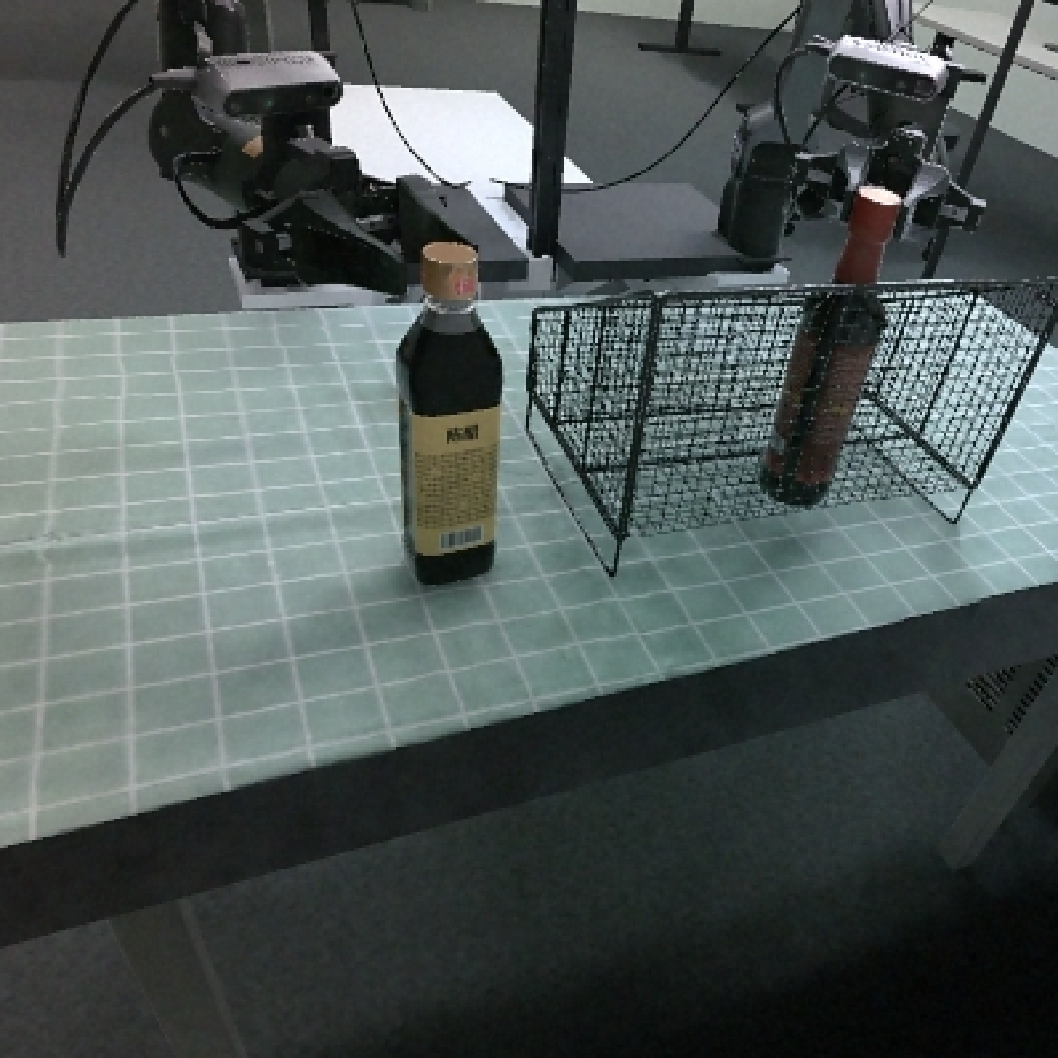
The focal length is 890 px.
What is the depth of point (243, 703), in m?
0.56
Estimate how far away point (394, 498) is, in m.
0.73
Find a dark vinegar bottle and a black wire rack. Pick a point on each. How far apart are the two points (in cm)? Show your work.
Dark vinegar bottle: at (434, 392), depth ≈ 55.6 cm
Black wire rack: at (639, 402), depth ≈ 59.4 cm
Offset across the image ≈ 12.7 cm
Depth offset = 59.4 - 55.6 = 3.8 cm
Straight-line distance = √(offset across the image² + depth offset²) = √(12.7² + 3.8²) = 13.3 cm
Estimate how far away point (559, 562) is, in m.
0.71
